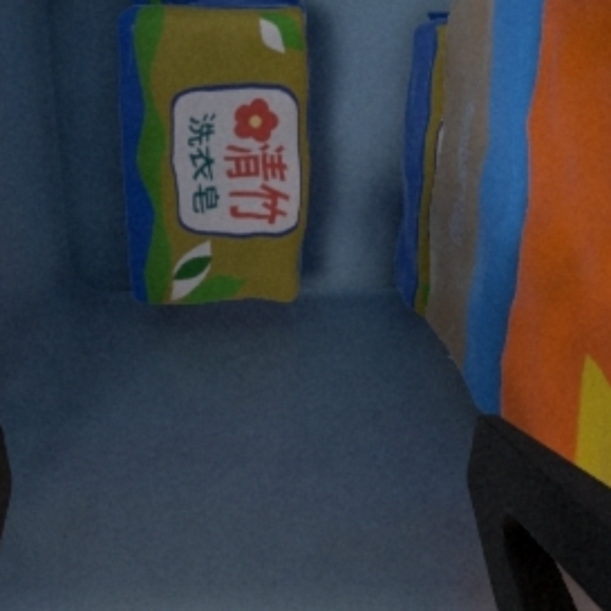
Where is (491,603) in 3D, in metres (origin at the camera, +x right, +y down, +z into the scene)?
(0.041, 0.067, 0.170)

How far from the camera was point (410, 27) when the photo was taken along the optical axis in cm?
25.5

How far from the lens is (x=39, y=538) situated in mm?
176

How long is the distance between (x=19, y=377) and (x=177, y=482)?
0.070m

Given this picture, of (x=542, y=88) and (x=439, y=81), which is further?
(x=439, y=81)

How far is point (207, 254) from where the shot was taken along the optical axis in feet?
0.831

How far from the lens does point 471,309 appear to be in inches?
8.22

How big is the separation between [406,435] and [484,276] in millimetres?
56

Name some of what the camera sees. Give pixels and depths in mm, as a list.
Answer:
- blue yellow soap packet (182,124): 230 mm

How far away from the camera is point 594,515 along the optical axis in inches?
3.23

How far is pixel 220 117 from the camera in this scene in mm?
232

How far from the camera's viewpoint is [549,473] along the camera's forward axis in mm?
92

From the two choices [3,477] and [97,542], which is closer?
[3,477]

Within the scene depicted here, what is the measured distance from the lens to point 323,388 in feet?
0.782

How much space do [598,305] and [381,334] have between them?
0.133 metres

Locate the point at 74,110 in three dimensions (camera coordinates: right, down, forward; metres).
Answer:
(-0.090, -0.076, 0.255)

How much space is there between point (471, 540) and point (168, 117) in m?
0.157
